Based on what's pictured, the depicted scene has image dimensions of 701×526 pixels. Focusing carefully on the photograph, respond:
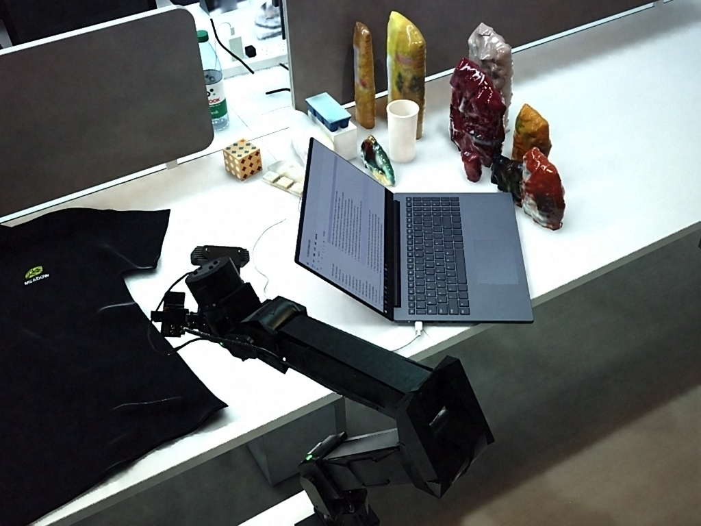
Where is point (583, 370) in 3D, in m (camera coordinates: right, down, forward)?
(0.647, 0.297, 2.259)

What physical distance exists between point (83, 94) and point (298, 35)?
45.4 cm

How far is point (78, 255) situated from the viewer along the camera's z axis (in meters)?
1.537

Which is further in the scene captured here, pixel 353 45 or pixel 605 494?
pixel 605 494

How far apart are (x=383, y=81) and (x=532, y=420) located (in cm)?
96.2

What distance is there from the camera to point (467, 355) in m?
2.311

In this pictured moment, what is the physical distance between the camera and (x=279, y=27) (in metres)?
2.158

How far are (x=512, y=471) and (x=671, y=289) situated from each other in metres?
0.849

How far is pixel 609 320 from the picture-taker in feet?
7.850

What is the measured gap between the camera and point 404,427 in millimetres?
785

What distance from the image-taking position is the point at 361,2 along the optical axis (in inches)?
67.89

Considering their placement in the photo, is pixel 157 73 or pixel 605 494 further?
pixel 605 494

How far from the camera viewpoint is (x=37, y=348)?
134.1cm

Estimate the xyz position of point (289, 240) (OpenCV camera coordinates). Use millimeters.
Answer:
(-117, -44, 1558)

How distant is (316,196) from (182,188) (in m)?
0.383

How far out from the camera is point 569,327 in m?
2.378

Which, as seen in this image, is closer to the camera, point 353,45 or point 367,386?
point 367,386

